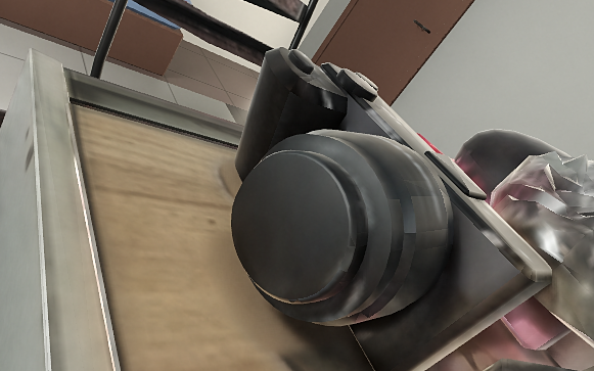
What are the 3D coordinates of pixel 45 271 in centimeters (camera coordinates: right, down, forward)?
(-6.4, 2.2, 11.5)

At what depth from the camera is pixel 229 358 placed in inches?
4.94

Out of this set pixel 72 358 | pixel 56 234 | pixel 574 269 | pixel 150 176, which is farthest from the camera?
pixel 150 176

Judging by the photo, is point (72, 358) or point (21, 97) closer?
point (72, 358)

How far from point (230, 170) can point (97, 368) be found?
11.6 centimetres

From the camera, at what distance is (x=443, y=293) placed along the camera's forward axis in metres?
0.141

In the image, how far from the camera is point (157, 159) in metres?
0.180

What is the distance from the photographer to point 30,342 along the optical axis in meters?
0.110

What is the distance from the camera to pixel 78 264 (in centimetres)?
12.3

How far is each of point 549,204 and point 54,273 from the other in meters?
0.163

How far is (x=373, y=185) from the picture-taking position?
11.9 cm

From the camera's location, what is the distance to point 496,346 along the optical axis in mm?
226

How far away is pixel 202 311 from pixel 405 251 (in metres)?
0.061

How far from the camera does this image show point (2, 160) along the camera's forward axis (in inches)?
7.39

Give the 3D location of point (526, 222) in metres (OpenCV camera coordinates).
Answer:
(0.083, 0.013, 0.164)

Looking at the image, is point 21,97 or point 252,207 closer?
point 252,207

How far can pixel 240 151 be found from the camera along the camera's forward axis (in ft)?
0.631

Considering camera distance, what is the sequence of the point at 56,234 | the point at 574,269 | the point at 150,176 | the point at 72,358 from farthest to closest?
the point at 150,176, the point at 574,269, the point at 56,234, the point at 72,358

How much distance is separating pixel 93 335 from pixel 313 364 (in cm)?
6.7

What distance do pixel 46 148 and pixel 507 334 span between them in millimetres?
238

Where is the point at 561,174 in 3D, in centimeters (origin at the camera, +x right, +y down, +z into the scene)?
(10.9, -0.5, 18.7)
